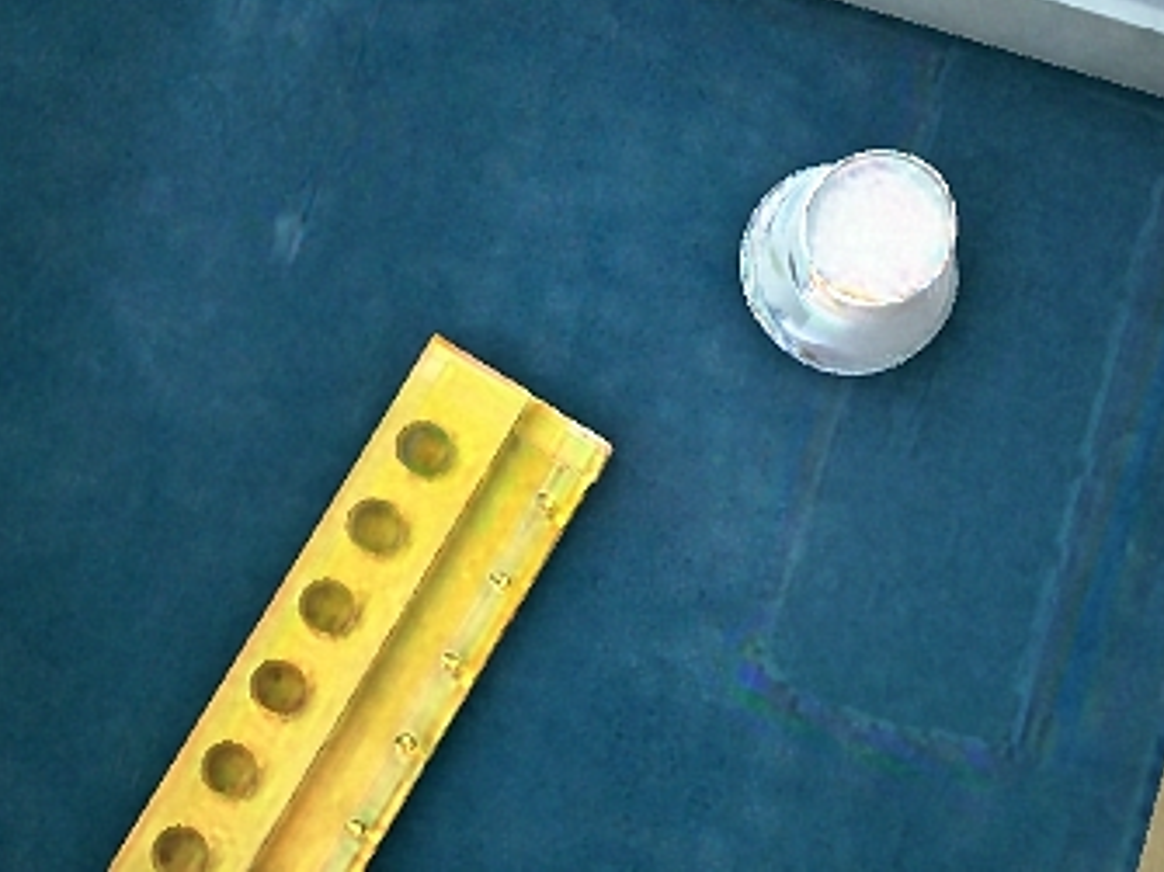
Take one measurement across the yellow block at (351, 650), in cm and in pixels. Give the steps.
True span ≈ 7.3 cm
Edge pixels: (271, 601), (454, 713)
Apparent span = √((454 - 271)² + (713 - 601)²) = 215 px
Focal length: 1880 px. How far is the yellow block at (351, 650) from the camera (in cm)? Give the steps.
Distance = focal length × true span / apparent span = 1880 × 7.3 / 215 = 63.8 cm
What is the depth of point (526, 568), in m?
0.650
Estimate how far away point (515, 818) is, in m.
0.653
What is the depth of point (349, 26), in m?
0.683
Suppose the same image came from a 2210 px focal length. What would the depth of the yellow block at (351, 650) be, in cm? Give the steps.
Distance = focal length × true span / apparent span = 2210 × 7.3 / 215 = 75.0 cm
